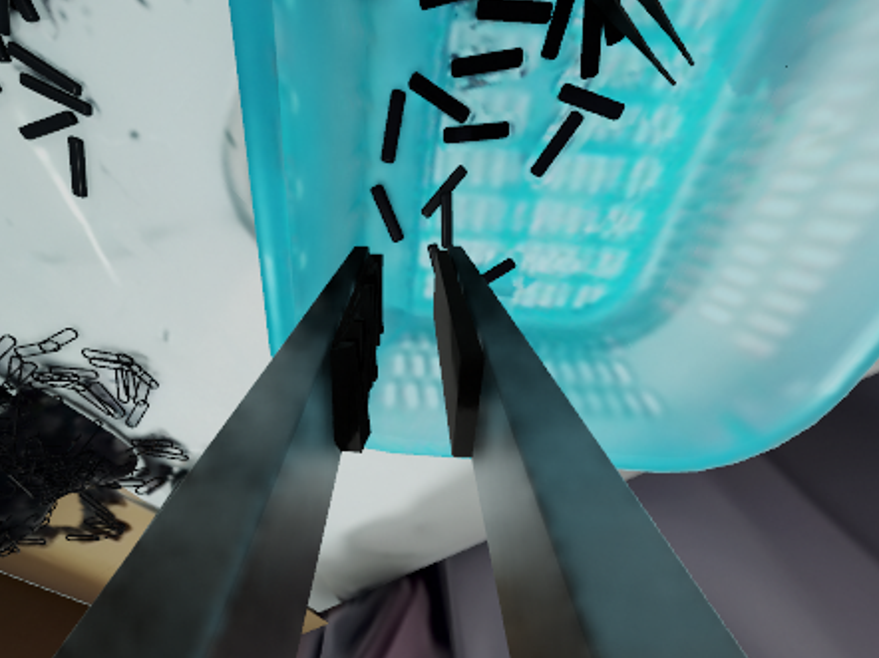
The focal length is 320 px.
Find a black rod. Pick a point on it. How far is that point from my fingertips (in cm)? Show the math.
Where the fingertips would meet: at (408, 282), depth ≈ 8.8 cm
Black rod: at (78, 152), depth ≈ 14.0 cm
Forward = object depth - fingertip depth = 14.0 - 8.8 = 5.2 cm
Right of the fingertips ≈ -14.1 cm
Down from the fingertips ≈ -6.0 cm
Total distance = √(forward² + right² + down²) = √(5.2² + (-14.1)² + (-6.0)²) = 16.2 cm
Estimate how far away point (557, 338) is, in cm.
17.4
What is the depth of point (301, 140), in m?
0.088
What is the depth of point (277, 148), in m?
0.082
